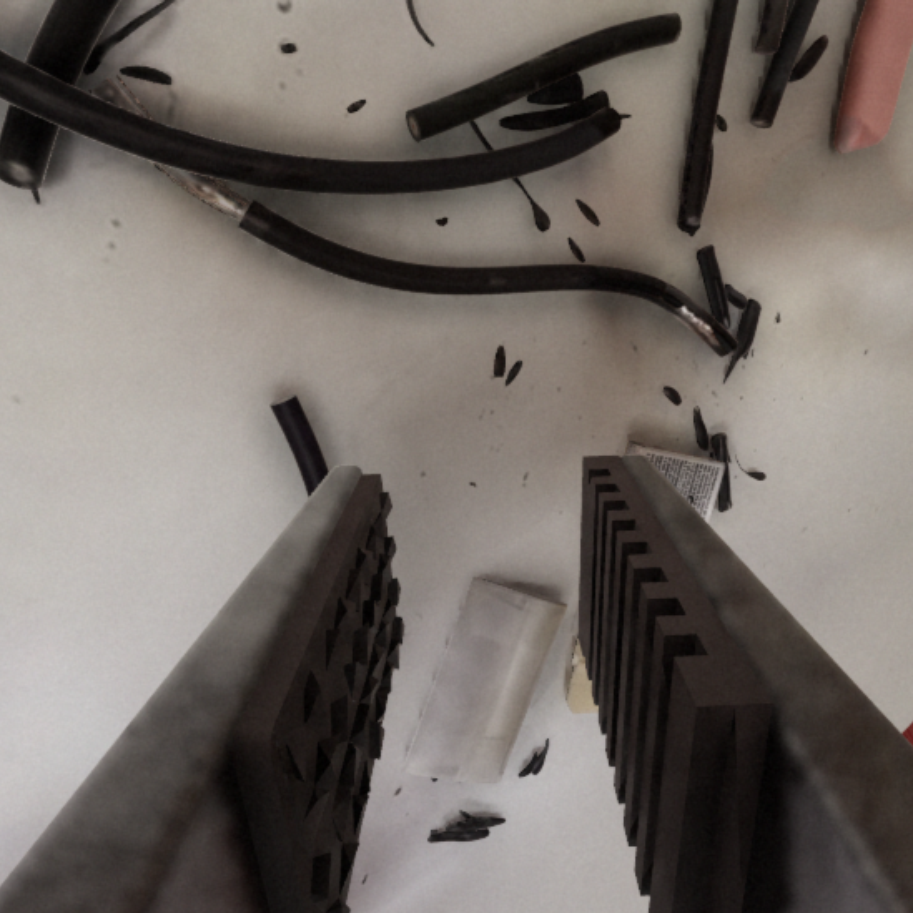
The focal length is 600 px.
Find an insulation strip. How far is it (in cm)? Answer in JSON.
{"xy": [536, 117], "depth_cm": 11.6}
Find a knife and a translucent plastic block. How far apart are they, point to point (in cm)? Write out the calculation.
Knife: at (885, 27), depth ≈ 14.2 cm
Translucent plastic block: at (489, 707), depth ≈ 14.0 cm
Offset in the image plane ≈ 18.4 cm
Depth offset = 14.2 - 14.0 = 0.2 cm
Distance = √(offset in the image plane² + depth offset²) = √(18.4² + 0.2²) = 18.4 cm
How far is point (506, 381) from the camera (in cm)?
12.7
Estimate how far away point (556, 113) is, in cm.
11.7
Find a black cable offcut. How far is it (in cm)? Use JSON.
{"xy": [509, 80], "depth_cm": 10.9}
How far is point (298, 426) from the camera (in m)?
0.105
